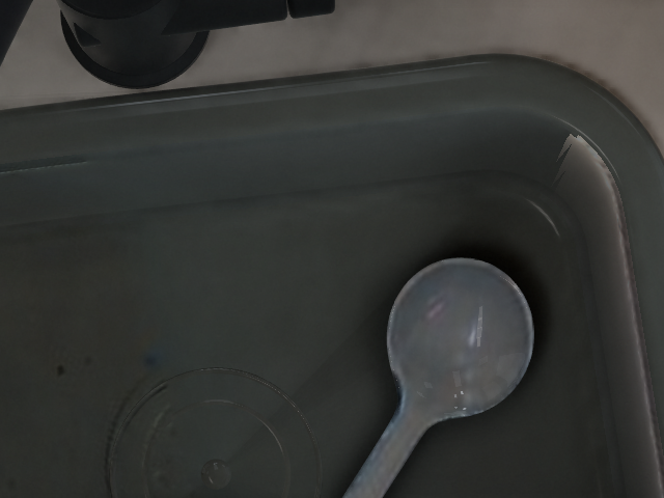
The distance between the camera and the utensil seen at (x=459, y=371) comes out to 57.5 cm.
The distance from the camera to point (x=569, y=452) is 57.6 cm.
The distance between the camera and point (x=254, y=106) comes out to 51.9 cm.
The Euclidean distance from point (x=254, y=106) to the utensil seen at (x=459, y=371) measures 10.3 cm.
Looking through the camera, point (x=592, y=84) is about 52.2 cm away.
